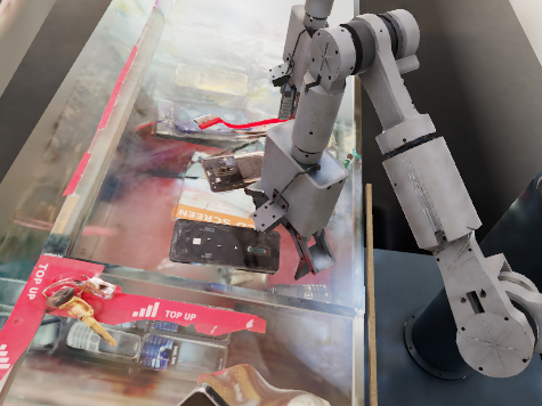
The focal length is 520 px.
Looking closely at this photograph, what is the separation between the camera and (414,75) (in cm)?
246.0

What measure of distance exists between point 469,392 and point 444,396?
0.216 ft

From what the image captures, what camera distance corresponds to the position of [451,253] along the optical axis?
454mm

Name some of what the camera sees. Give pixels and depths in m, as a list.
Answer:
- black phone back cover (215, 237): 0.778 m
- red brush (209, 122): 0.921 m

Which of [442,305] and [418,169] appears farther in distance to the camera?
[442,305]

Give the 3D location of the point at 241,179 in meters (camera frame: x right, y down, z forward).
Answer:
(-0.049, -0.038, 0.854)

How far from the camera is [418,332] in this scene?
1250mm

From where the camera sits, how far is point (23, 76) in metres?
2.03

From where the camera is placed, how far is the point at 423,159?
1.444 feet

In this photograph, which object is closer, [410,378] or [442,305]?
[442,305]

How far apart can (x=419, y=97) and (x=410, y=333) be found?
137.5 cm

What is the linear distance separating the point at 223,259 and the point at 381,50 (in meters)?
0.41

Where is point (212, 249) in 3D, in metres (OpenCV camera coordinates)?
(-0.085, 0.068, 0.764)

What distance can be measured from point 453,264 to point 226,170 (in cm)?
47.8

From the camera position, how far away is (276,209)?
0.61 m

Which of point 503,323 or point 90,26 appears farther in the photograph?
point 90,26

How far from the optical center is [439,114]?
2303 mm

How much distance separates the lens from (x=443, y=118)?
2292mm
